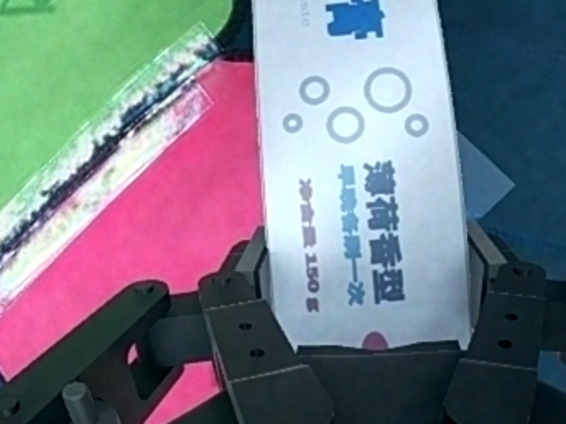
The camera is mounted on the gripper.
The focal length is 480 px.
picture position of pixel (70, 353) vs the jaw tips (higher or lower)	lower
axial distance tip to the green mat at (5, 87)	0.14 m
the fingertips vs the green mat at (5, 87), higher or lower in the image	lower
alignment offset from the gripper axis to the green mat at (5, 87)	left 0.25 m, then up 0.05 m
